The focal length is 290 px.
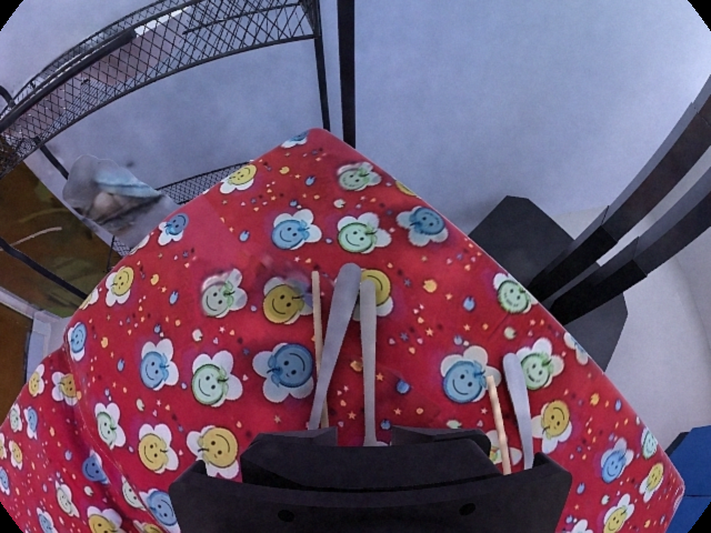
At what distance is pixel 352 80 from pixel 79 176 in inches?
18.16

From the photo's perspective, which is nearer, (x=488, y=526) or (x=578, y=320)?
(x=488, y=526)

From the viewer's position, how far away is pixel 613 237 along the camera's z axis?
1.291 ft

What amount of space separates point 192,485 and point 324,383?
0.389 ft

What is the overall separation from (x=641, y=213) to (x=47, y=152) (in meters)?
1.085

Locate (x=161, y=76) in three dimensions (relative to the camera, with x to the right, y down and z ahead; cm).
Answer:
(-18.3, -18.0, 19.3)

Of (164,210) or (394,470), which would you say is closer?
(394,470)

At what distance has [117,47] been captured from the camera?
12.2cm

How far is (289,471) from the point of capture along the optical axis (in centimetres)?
6.4

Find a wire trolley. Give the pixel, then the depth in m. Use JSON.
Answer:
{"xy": [114, 42], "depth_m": 0.118}

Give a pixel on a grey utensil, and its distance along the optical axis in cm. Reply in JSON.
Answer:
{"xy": [513, 379], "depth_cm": 16.1}

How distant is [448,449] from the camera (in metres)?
0.070

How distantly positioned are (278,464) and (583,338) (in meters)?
0.912

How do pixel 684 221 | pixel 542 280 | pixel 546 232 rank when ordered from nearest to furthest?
pixel 684 221 → pixel 542 280 → pixel 546 232

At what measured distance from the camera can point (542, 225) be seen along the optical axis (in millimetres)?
825

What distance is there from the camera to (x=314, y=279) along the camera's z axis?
7.80 inches

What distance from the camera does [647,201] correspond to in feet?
0.983

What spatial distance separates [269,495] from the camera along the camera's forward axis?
0.049 meters

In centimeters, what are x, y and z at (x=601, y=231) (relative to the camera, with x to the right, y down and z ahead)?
(45.9, -6.5, 41.0)
